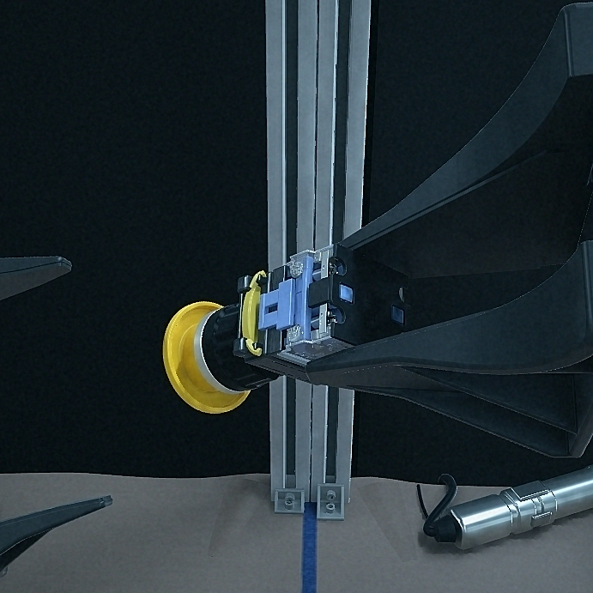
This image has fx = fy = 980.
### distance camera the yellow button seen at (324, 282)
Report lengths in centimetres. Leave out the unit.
27.5

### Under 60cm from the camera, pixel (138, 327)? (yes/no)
no

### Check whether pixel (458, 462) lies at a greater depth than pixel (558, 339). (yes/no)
yes

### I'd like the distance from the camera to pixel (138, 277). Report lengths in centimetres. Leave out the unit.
118.7

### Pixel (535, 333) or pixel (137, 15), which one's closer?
pixel (535, 333)

